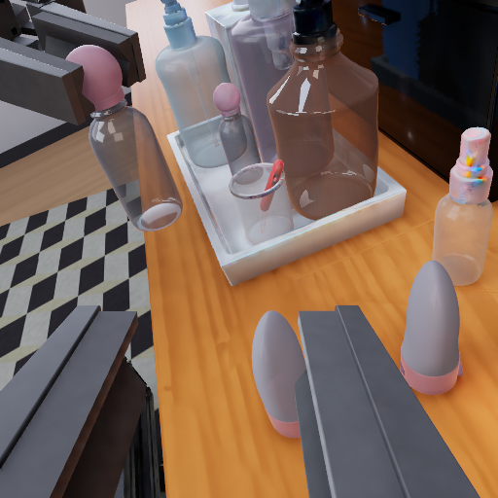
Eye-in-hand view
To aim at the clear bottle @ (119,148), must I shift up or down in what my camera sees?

up

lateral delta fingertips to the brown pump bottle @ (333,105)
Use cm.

right 6.2

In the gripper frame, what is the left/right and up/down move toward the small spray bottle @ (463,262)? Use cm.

right 14.5 and down 5.9

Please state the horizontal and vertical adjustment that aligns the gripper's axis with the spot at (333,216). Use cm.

right 7.2 and down 5.0

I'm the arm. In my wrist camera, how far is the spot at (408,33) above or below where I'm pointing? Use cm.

up 8.4

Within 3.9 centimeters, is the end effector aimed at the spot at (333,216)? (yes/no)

no

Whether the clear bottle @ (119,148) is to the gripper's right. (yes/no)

no

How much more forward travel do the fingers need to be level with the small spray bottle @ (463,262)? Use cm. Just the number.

18.0

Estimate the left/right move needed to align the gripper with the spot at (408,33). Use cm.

right 13.5

